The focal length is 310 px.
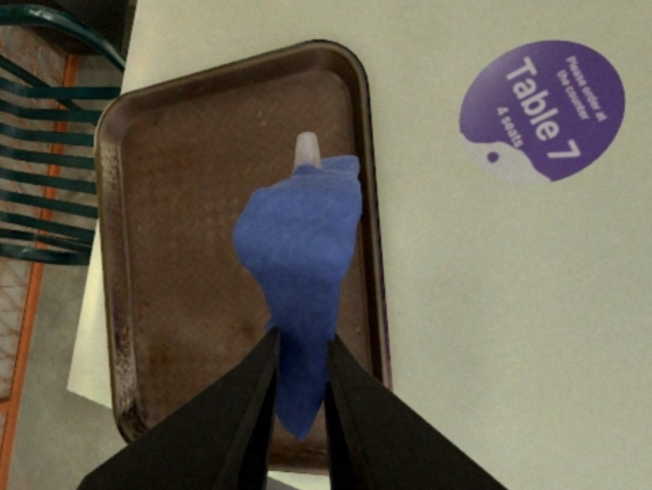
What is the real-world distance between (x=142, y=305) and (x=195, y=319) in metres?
0.074

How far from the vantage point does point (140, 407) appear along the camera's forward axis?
334 millimetres

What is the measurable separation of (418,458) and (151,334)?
378mm

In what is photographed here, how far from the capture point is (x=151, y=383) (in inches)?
13.20

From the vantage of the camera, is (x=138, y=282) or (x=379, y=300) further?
(x=138, y=282)

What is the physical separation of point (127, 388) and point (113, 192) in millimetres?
235

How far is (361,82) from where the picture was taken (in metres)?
0.307

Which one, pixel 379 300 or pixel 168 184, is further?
pixel 168 184

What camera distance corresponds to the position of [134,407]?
0.331 m

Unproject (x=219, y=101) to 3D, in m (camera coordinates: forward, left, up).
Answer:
(0.354, 0.122, 0.158)

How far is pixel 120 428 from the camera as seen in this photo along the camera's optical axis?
0.315 metres

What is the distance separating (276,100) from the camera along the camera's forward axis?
1.122 feet

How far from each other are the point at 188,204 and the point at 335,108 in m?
0.190

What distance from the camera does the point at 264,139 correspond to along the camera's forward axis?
1.116 ft

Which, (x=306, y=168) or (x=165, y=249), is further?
(x=165, y=249)

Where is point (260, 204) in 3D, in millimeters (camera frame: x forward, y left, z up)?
(113, 25, 14)

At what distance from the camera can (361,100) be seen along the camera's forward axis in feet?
1.002
